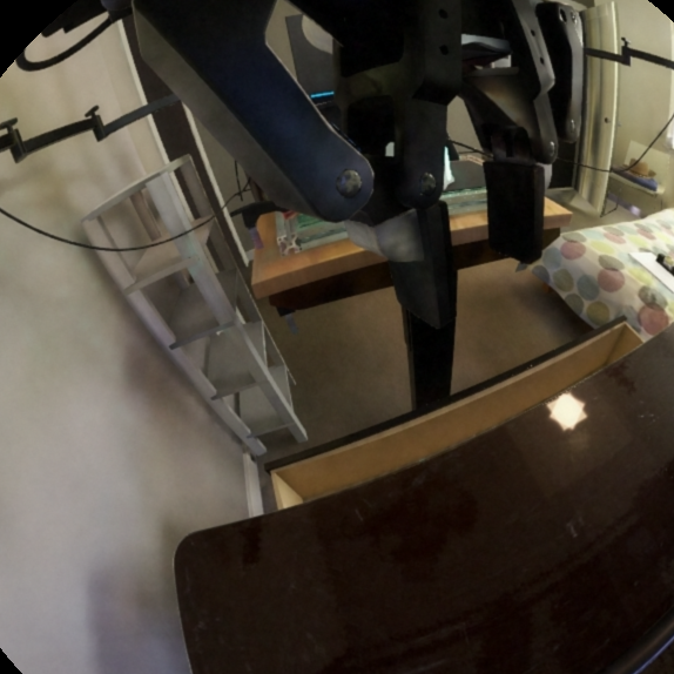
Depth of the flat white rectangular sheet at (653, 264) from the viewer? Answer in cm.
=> 87.3 cm
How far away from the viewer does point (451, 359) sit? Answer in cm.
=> 72.6 cm
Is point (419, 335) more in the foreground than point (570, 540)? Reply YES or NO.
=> NO
